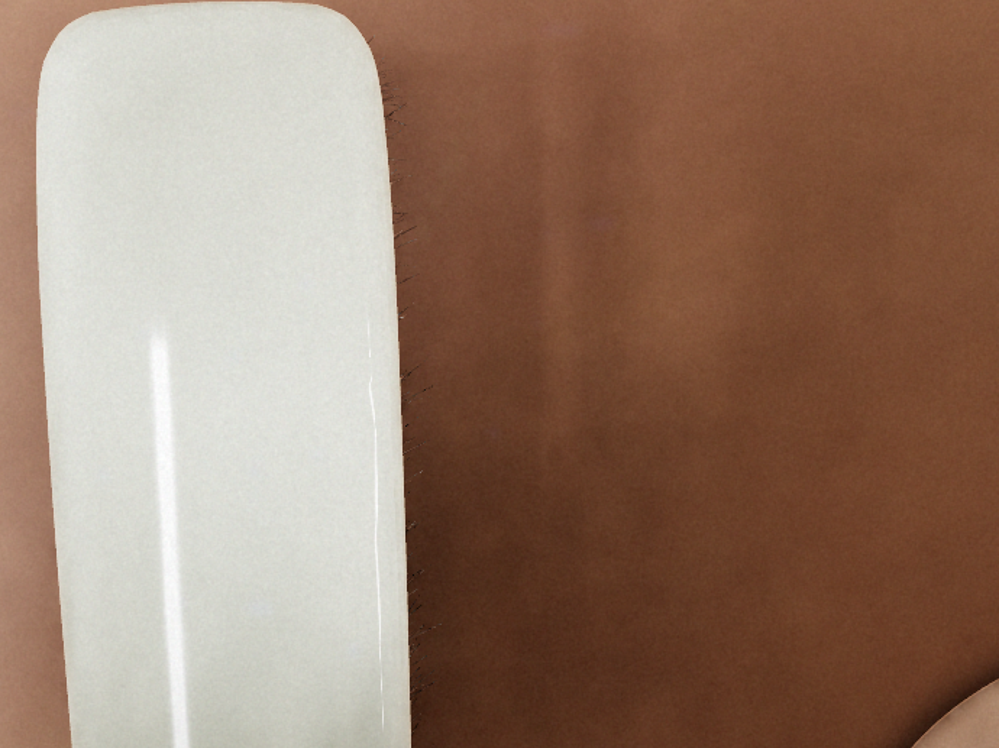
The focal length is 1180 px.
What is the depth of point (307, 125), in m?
0.121
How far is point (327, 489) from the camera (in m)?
0.125
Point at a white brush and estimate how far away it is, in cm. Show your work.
Location: (177, 375)
Endpoints: (55, 524), (403, 506)
Size in the image = sqrt((403 - 55)^2 + (524 - 506)^2) = 348 px
Actual size: about 3.8 cm
Depth = focal length * actual size / size in the image = 1180 * 3.8 / 348 = 12.9 cm
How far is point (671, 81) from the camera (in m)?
0.199
